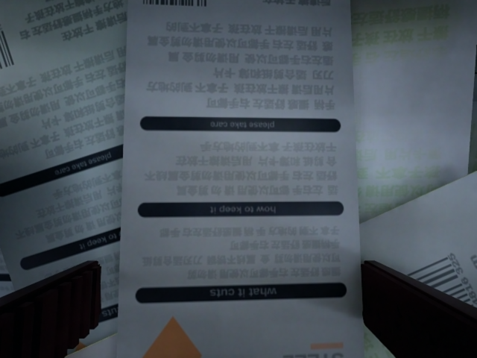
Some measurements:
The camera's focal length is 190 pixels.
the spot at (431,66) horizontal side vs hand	right
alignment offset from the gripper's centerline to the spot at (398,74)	7.5 cm right / 8.9 cm up
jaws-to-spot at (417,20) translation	8.1 cm right / 11.2 cm up / 0.7 cm forward
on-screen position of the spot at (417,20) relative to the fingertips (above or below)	above
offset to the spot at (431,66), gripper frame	8.9 cm right / 9.2 cm up / 1.0 cm forward
